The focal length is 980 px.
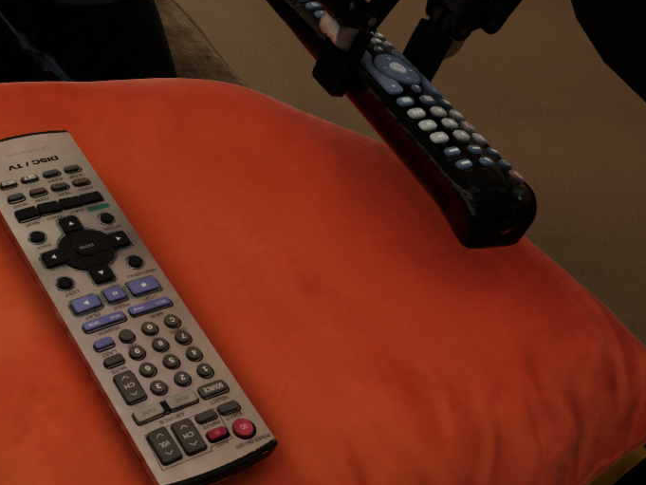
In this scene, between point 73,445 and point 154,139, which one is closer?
point 73,445

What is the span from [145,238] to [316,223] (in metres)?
0.090

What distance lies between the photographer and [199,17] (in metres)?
2.207

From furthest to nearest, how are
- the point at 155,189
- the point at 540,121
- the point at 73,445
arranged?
the point at 540,121
the point at 155,189
the point at 73,445

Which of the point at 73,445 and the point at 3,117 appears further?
the point at 3,117

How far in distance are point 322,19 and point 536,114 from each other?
5.733 ft

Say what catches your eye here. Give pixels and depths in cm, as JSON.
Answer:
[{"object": "black remote controller", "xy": [418, 138], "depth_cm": 45.8}, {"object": "grey remote controller", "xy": [98, 305], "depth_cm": 39.0}]

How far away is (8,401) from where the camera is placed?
1.209ft

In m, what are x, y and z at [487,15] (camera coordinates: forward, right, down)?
(0.511, 0.084, -0.116)

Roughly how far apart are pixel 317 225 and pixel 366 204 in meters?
0.037

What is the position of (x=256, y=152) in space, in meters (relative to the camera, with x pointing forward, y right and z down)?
(0.520, -0.035, -0.047)

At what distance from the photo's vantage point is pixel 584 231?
5.982 ft

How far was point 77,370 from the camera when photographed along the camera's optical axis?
1.260ft

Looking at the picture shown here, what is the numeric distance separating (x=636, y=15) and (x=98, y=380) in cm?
55.8

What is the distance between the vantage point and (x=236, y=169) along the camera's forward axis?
506 millimetres

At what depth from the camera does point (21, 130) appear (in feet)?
1.624

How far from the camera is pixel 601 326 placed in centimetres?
51.0

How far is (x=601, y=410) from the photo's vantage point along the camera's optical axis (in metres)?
0.491
